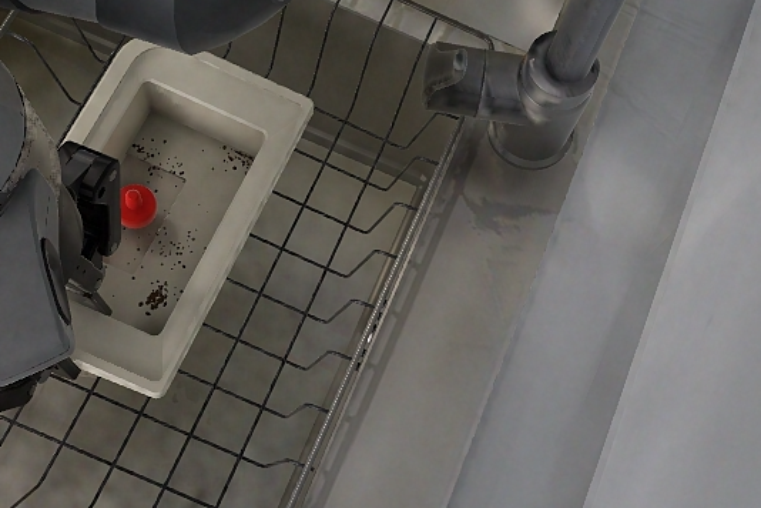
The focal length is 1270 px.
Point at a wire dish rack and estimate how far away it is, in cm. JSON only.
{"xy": [301, 480], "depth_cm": 64.1}
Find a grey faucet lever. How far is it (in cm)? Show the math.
Location: (446, 63)
Edges: (447, 112), (457, 44)
Span in pixels = √((457 - 447)² + (112 - 44)²) = 69 px
True span ≈ 3.6 cm
Depth = focal length · true span / span in pixels = 1270 · 3.6 / 69 = 66.3 cm
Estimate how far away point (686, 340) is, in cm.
61.5
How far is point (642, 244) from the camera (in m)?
0.731
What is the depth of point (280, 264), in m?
0.853
